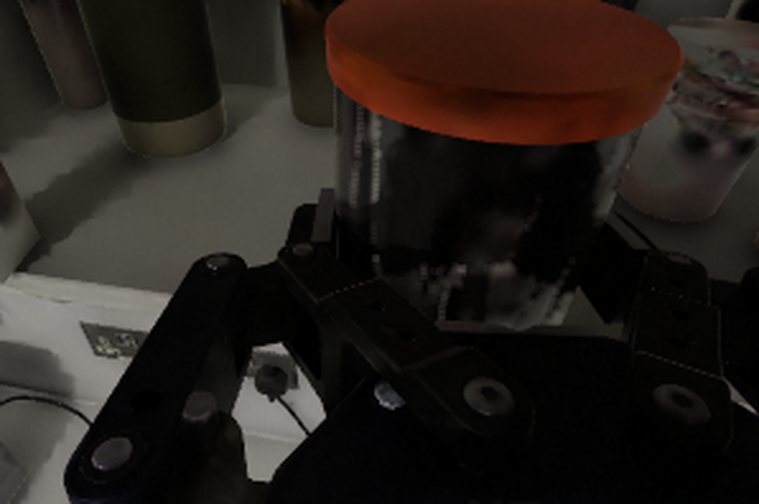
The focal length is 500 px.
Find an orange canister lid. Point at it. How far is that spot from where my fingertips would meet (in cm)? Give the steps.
Where the fingertips would meet: at (447, 208), depth ≈ 16.6 cm
Orange canister lid: at (467, 42), depth ≈ 10.2 cm
Forward = object depth - fingertip depth = 10.2 - 16.6 = -6.4 cm
Right of the fingertips ≈ -0.8 cm
Down from the fingertips ≈ -3.5 cm
Total distance = √(forward² + right² + down²) = √((-6.4)² + (-0.8)² + (-3.5)²) = 7.3 cm
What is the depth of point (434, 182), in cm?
9.9
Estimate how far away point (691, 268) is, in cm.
10.9
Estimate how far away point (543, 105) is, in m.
0.083
